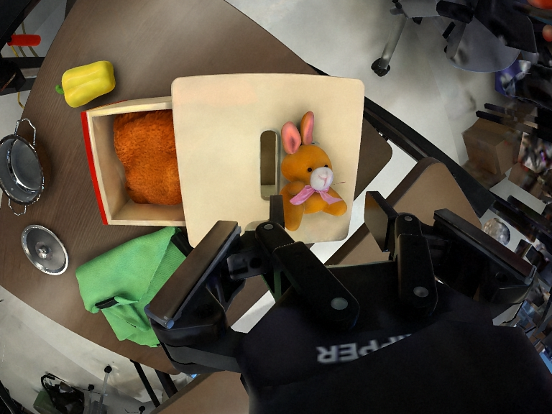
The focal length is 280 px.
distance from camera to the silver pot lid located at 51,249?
0.335 m from the camera.
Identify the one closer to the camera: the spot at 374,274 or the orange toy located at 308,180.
Closer: the spot at 374,274
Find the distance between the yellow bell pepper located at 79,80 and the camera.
Somewhere near 0.217 m.
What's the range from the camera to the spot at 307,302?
0.078 m from the camera.
